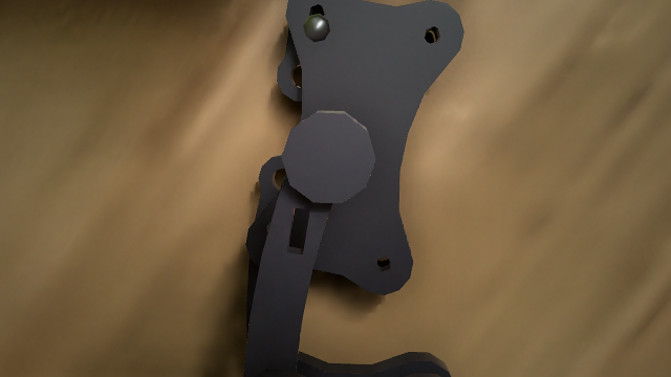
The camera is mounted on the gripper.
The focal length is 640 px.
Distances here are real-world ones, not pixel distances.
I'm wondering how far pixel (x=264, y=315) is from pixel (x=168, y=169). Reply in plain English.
About 1.9 inches, straight-line.
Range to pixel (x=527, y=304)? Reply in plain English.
It's 4.7 inches away.
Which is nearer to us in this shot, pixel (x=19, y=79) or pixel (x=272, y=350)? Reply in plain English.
Going with pixel (x=272, y=350).
